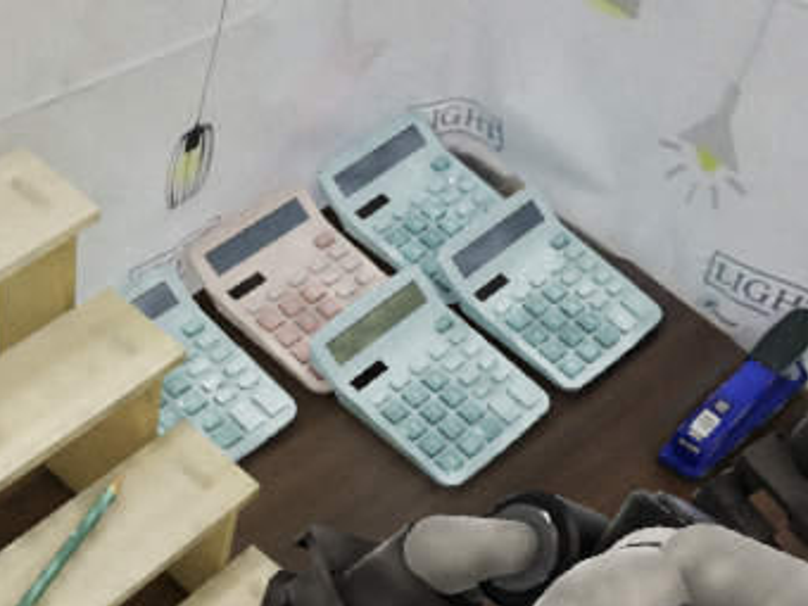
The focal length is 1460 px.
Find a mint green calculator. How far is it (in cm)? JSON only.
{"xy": [500, 291], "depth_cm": 113.0}
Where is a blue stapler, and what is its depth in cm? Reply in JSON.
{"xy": [690, 450], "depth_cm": 105.1}
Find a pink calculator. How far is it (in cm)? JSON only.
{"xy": [260, 274], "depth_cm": 111.2}
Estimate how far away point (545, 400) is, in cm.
108.4
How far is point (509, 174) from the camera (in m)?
1.228
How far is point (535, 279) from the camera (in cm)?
113.8
